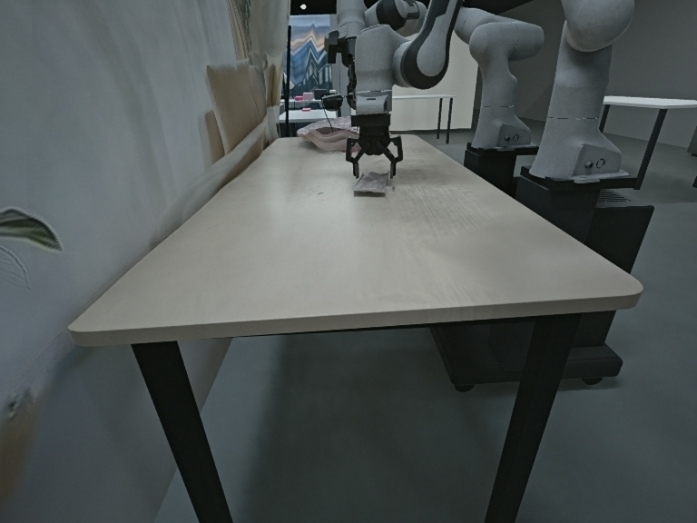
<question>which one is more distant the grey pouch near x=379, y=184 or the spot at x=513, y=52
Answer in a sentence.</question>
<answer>From the camera's viewpoint, the farther of the grey pouch near x=379, y=184 and the spot at x=513, y=52 is the spot at x=513, y=52.</answer>
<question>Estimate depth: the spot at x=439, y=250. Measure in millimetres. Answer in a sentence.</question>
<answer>The estimated depth of the spot at x=439, y=250 from the camera is 583 mm.</answer>
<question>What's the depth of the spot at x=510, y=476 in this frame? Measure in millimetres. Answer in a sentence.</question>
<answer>The distance from the camera to the spot at x=510, y=476 is 694 mm.</answer>
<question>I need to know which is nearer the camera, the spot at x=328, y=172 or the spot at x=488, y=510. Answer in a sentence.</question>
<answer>Between the spot at x=328, y=172 and the spot at x=488, y=510, the one more in the foreground is the spot at x=488, y=510.</answer>
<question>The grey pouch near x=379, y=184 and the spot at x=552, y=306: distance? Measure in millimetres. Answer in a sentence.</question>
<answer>Measured in 3D, the distance from the grey pouch near x=379, y=184 to the spot at x=552, y=306 is 552 mm.</answer>
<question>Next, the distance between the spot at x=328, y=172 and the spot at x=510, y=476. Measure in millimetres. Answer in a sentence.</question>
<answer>The distance separating the spot at x=328, y=172 and the spot at x=510, y=476 is roughly 893 mm.</answer>
